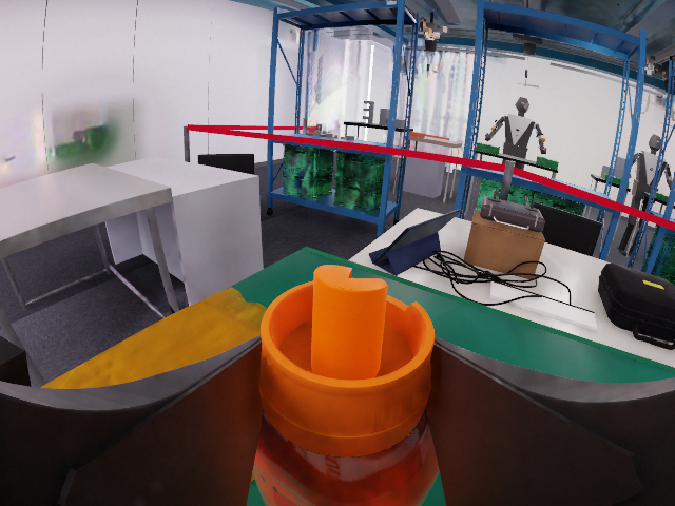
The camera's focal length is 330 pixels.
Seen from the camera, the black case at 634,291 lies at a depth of 57 cm.
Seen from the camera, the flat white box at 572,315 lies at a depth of 62 cm.
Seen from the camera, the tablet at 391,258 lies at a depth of 77 cm.
